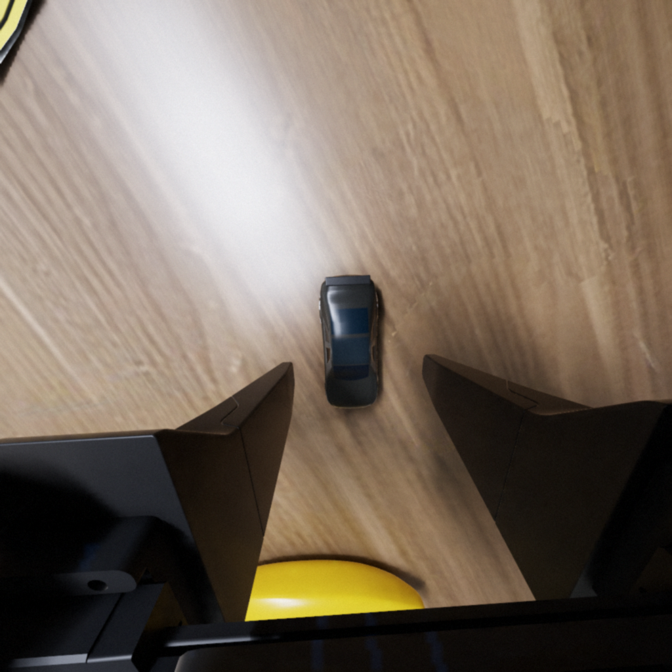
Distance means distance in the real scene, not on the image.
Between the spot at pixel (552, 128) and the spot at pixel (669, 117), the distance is 5.1 centimetres.
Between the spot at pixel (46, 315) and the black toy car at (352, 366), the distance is 17.1 centimetres.
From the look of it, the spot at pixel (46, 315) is 14.6 centimetres from the camera.
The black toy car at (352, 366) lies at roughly 13.1 centimetres from the camera.
